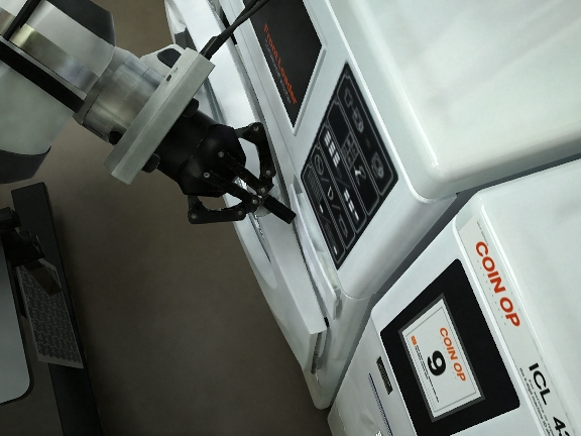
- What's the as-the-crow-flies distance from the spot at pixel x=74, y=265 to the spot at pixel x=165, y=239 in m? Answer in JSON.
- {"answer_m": 0.21}
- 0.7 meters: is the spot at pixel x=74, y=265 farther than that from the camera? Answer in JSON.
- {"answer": true}
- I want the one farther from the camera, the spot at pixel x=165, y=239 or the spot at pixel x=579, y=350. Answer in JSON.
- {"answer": "spot at pixel x=165, y=239"}
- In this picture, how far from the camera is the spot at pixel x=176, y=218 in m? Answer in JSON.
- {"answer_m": 1.70}
